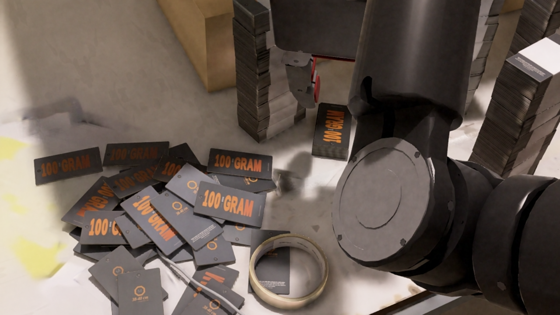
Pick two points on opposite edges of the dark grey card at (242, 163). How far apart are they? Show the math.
True size ≈ 9.0 cm
Edge pixels: (208, 159), (272, 168)
Size in the image = √((272 − 208)² + (168 − 159)²) = 65 px
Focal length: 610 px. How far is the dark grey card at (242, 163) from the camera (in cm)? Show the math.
Depth = focal length × true size / size in the image = 610 × 9.0 / 65 = 84.5 cm
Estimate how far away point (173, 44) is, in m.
1.050
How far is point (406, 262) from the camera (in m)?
0.312
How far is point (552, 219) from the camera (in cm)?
27.9
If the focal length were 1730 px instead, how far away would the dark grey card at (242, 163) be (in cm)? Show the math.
Depth = focal length × true size / size in the image = 1730 × 9.0 / 65 = 239.5 cm
